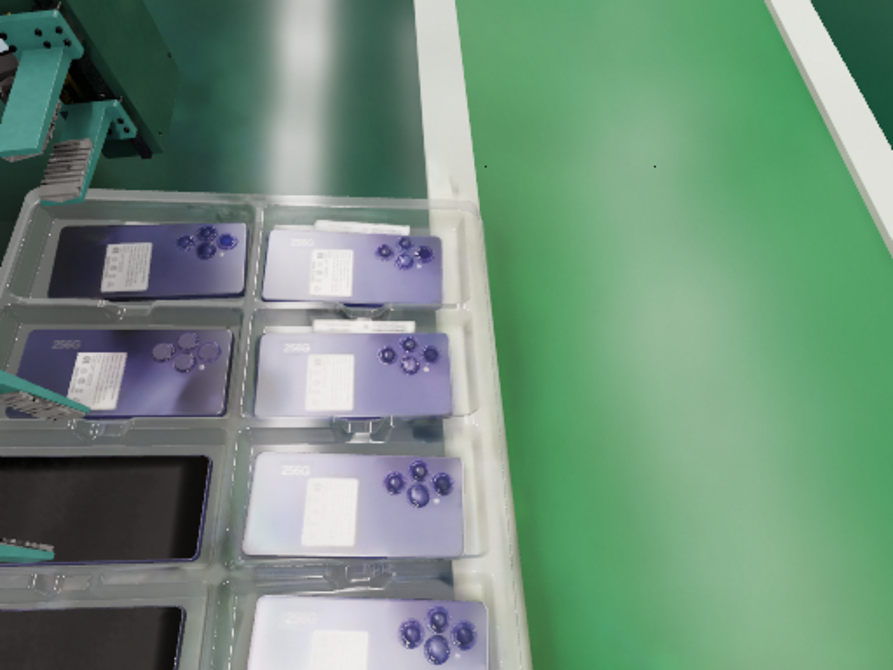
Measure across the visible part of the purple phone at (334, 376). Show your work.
True size ≈ 16.4 cm
Edge pixels: (254, 376), (451, 376)
Apparent size = 451 − 254 = 197 px
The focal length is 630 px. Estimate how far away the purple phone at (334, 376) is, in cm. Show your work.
Distance = focal length × true size / apparent size = 630 × 16.4 / 197 = 52.4 cm
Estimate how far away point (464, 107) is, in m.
0.725
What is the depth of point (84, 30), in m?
0.375
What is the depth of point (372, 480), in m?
0.493
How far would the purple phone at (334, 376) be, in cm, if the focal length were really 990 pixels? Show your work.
Distance = focal length × true size / apparent size = 990 × 16.4 / 197 = 82.4 cm
